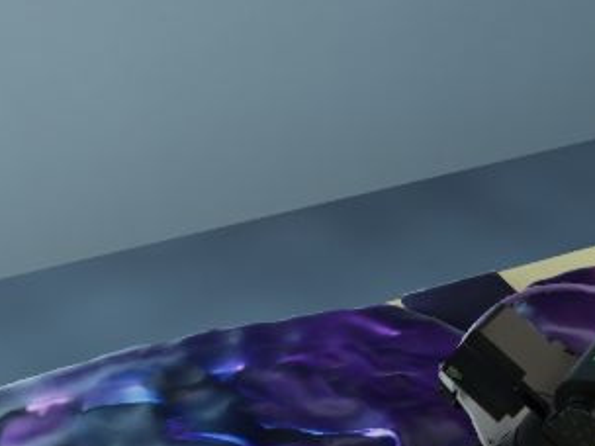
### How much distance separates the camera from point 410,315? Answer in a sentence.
The camera depth at point 410,315 is 117 cm.

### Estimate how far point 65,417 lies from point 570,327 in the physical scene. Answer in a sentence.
The direct distance between point 570,327 and point 65,417 works out to 54 cm.

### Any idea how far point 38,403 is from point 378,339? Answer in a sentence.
As the crow flies, point 38,403 to point 378,339 is 35 cm.

